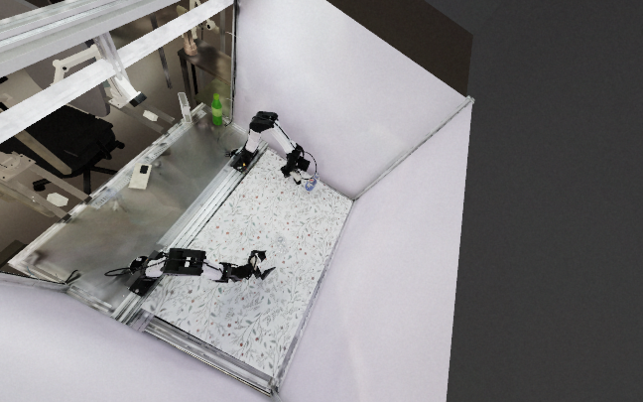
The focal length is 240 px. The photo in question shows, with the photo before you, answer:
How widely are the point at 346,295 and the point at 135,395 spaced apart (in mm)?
713

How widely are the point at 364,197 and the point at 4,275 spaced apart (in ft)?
5.044

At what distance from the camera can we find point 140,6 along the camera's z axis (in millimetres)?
619

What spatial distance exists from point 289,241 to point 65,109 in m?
1.716

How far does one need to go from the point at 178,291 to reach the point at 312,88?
1.179 meters

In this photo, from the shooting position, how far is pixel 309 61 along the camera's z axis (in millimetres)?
1070

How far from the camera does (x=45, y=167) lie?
1.355 m

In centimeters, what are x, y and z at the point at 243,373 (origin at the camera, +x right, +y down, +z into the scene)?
(-36.9, 82.2, 112.2)

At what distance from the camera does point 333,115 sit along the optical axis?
1.243 m

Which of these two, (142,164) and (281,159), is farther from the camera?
(281,159)

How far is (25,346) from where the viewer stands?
0.460 meters

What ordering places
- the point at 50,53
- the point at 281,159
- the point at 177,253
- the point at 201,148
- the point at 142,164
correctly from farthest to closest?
the point at 281,159, the point at 201,148, the point at 142,164, the point at 177,253, the point at 50,53

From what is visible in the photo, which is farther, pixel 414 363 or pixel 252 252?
pixel 252 252

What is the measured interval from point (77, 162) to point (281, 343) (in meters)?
1.627

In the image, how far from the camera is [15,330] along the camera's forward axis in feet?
1.637

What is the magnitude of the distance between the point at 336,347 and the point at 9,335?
0.817m

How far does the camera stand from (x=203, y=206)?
4.320ft

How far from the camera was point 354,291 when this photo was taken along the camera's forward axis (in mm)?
955

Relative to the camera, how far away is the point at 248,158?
1456 millimetres

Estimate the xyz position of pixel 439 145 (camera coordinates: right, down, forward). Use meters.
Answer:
(0.485, -0.228, 0.979)

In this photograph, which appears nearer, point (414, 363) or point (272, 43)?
point (414, 363)

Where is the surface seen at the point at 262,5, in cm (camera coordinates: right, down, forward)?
(-24.3, -80.9, 96.8)

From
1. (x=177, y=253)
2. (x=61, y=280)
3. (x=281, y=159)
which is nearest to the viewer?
(x=177, y=253)
